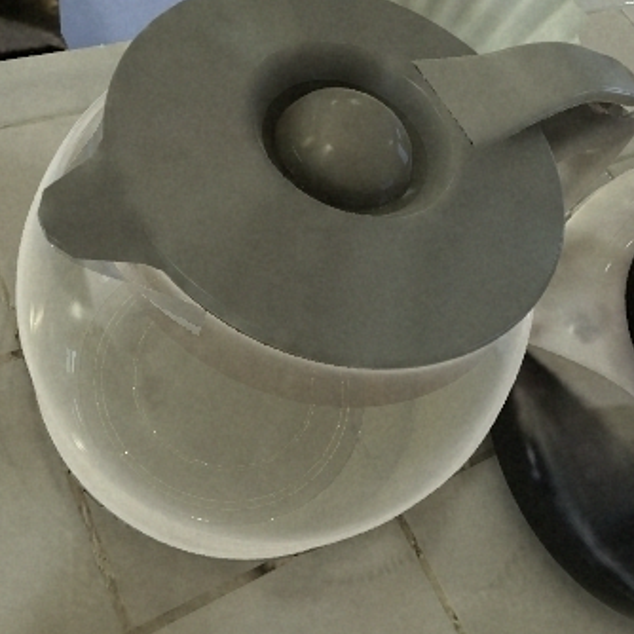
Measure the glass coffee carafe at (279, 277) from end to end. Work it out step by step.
Real size ≈ 15.5 cm
Edges: (148, 538), (414, 11)
Apparent size = √((414 − 148)² + (538 − 11)²) = 590 px
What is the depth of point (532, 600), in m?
0.255
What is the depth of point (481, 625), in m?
0.247
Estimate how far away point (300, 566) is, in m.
0.243
